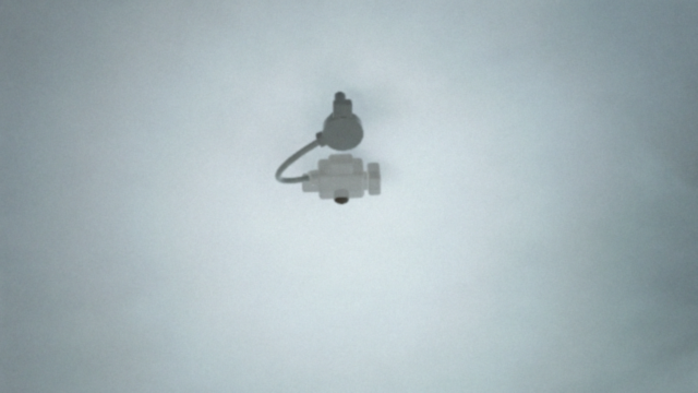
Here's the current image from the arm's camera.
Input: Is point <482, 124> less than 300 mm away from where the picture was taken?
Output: yes
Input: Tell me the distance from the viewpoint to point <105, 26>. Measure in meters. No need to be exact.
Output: 0.17 m
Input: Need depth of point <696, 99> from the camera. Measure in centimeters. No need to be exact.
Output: 19 cm
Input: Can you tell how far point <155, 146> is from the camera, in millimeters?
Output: 187 mm
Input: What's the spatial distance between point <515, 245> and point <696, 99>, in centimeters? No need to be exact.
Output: 6 cm
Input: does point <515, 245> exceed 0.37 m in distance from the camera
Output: no
